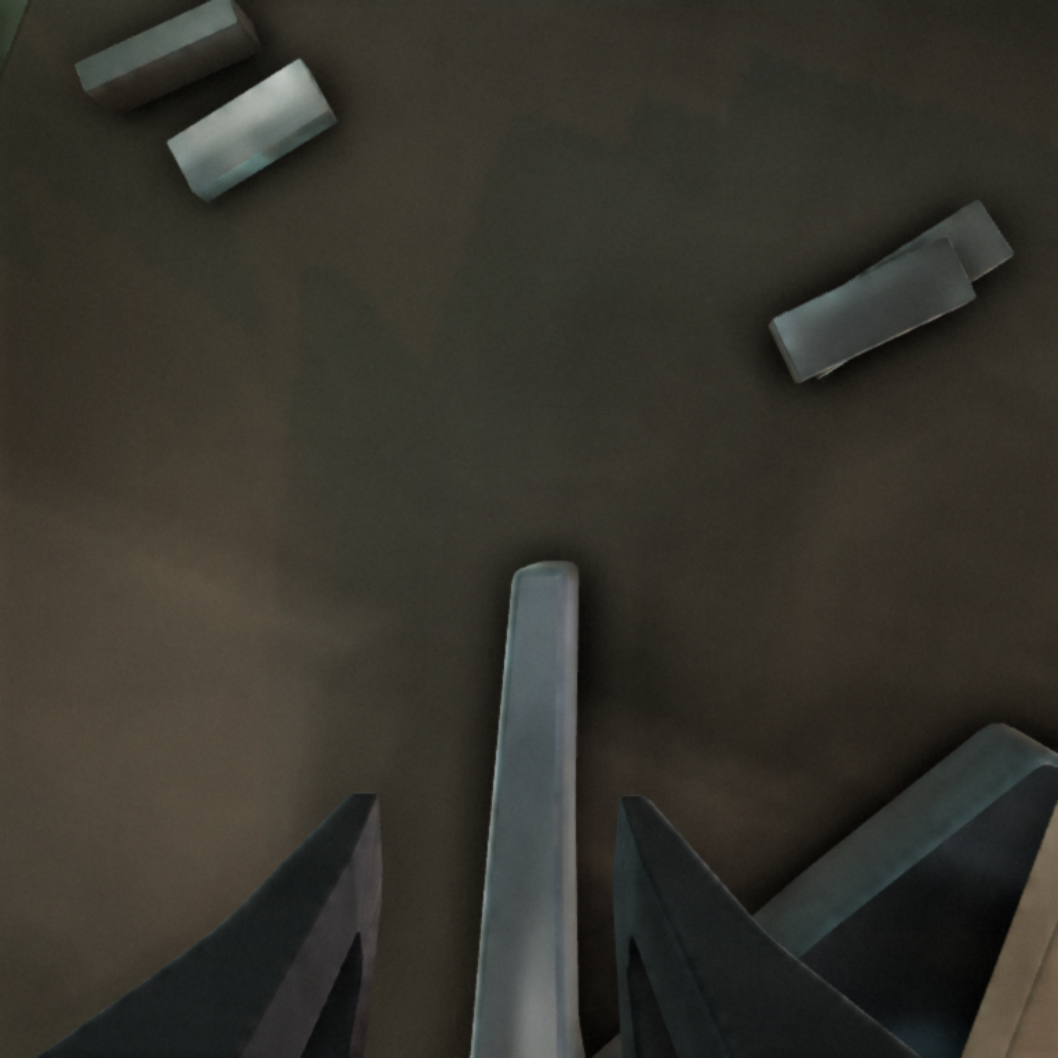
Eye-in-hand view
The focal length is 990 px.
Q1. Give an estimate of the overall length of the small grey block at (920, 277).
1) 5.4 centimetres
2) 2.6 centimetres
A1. 2

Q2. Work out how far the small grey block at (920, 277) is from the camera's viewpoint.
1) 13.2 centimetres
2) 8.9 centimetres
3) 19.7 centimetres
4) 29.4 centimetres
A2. 1

